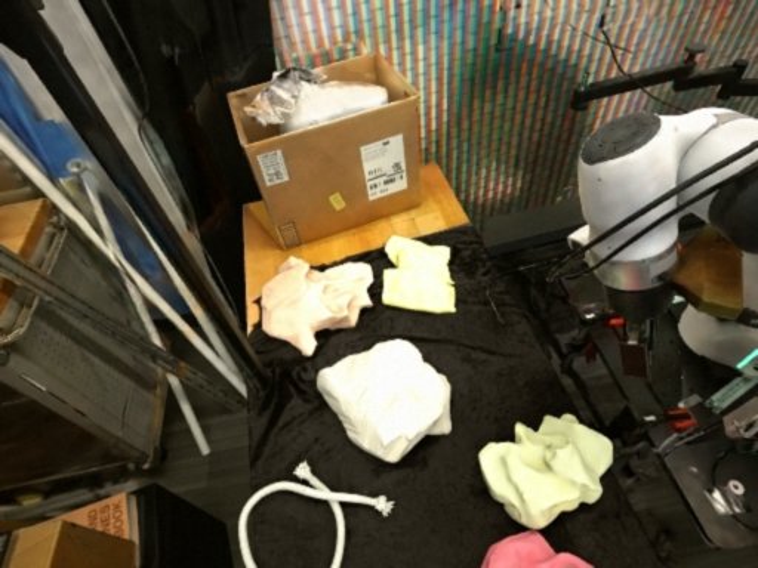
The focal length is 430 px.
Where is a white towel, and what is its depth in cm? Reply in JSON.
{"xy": [388, 394], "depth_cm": 74.3}
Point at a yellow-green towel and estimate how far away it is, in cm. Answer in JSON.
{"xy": [425, 272], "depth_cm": 94.6}
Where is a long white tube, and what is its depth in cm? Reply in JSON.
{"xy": [73, 215], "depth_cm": 125.3}
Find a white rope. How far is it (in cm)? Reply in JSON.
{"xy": [341, 528], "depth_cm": 67.7}
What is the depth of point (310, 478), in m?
0.724
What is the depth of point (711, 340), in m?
0.783
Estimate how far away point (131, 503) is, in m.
1.077
